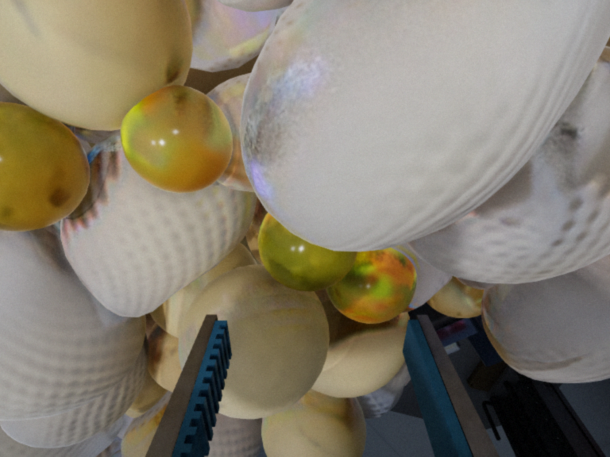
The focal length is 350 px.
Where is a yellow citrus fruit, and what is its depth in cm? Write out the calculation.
Position in the image: (1, 175)
Endpoints: (3, 230), (10, 102)
Apparent span = √((10 − 3)² + (230 − 102)²) = 128 px
Physical span ≈ 4.9 cm
Depth = focal length × physical span ÷ apparent span = 350 × 4.9 ÷ 128 = 13.4 cm
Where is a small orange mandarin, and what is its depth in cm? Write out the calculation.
Position in the image: (186, 134)
Endpoints: (131, 167), (223, 115)
Apparent span = √((223 − 131)² + (167 − 115)²) = 106 px
Physical span ≈ 4.3 cm
Depth = focal length × physical span ÷ apparent span = 350 × 4.3 ÷ 106 = 14.2 cm
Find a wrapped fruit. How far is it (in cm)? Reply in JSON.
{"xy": [2, 359], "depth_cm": 16.0}
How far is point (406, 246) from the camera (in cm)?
19.2
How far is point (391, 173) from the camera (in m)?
0.078
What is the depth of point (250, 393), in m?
0.163
